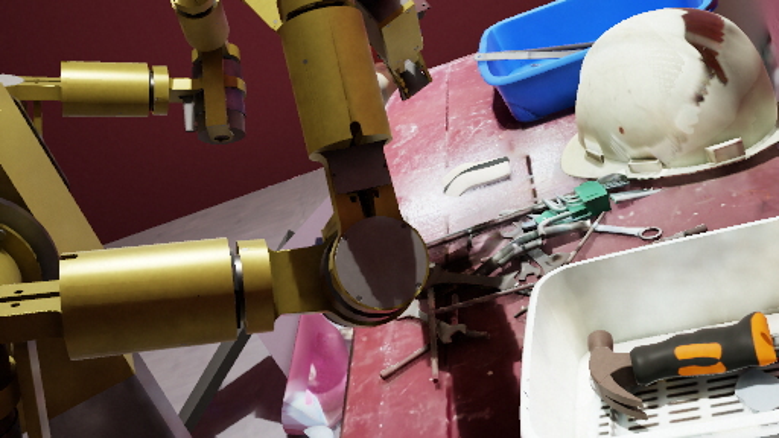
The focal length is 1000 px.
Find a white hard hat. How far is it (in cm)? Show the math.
Pixel: (714, 93)
Endpoints: (577, 94), (774, 94)
Apparent size = 774 − 577 = 197 px
Actual size ≈ 22.7 cm
Depth = focal length × actual size / apparent size = 1000 × 22.7 / 197 = 115.2 cm
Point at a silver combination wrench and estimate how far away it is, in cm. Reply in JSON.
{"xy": [616, 230], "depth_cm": 111.0}
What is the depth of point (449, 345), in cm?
105.5
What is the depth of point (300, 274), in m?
0.79
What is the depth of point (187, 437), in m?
1.32
